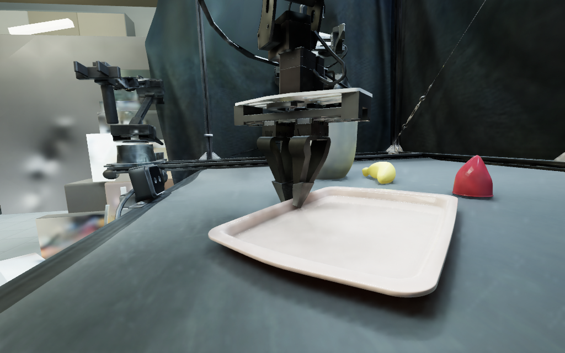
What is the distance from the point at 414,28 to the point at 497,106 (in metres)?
0.475

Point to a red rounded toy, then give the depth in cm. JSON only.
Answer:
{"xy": [475, 183], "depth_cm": 30.4}

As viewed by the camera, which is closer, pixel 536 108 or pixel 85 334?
pixel 85 334

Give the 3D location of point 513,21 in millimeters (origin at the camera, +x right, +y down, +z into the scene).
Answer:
(539, -361, 589)

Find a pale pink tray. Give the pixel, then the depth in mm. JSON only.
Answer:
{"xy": [341, 239], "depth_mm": 188}

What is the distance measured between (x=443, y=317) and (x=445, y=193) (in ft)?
0.899

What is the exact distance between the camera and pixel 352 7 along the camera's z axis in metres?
0.964

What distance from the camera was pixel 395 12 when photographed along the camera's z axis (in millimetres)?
966

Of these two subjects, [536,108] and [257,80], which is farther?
[257,80]

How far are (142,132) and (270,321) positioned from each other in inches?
32.12

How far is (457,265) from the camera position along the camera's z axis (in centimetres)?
15.0

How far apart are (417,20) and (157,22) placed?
0.978 meters

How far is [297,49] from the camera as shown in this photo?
246 millimetres

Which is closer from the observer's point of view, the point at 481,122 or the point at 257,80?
the point at 481,122

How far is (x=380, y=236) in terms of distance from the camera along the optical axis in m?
0.190

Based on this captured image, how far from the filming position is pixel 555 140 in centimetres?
52.2

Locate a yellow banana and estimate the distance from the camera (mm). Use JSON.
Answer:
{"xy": [388, 174], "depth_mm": 417}

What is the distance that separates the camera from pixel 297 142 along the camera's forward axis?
0.239 m

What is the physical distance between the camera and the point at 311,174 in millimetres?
271

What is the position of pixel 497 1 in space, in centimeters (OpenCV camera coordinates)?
(52.4, -42.7, 61.6)
